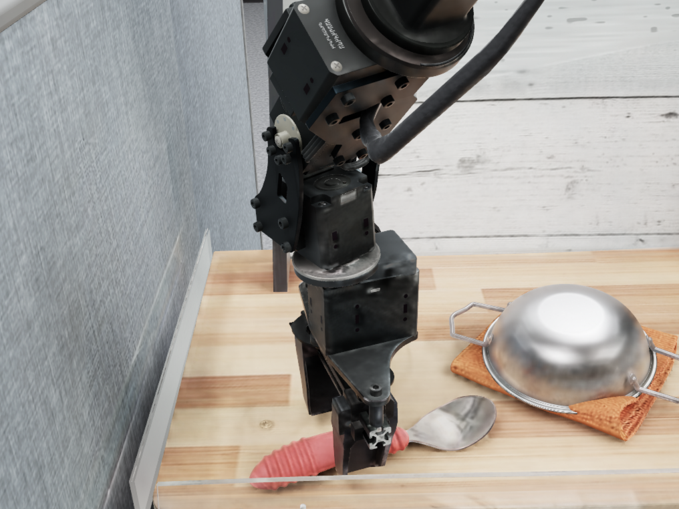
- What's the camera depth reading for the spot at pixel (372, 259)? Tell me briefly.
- Estimated at 36.0 centimeters.
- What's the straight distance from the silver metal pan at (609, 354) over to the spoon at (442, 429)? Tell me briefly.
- Roughly 9.9 centimeters.
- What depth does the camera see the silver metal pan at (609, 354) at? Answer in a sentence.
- It's about 44.2 centimeters away.
